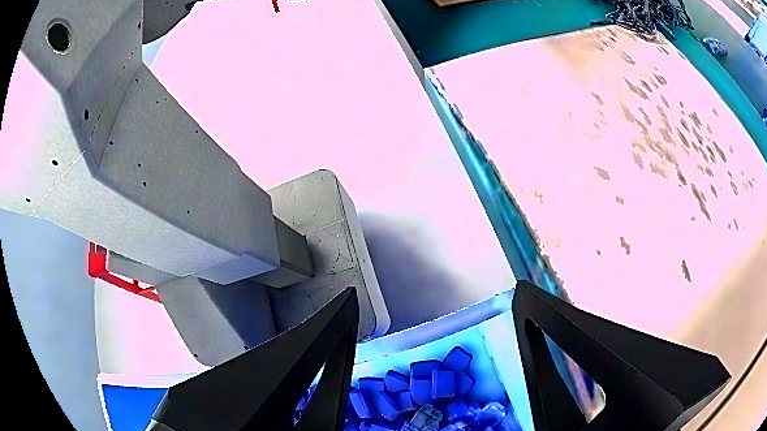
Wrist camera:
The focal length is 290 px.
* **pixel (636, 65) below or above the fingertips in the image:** above
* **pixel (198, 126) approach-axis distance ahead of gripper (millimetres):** 276
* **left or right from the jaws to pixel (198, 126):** left
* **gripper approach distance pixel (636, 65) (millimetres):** 159
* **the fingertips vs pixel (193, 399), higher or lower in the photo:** higher
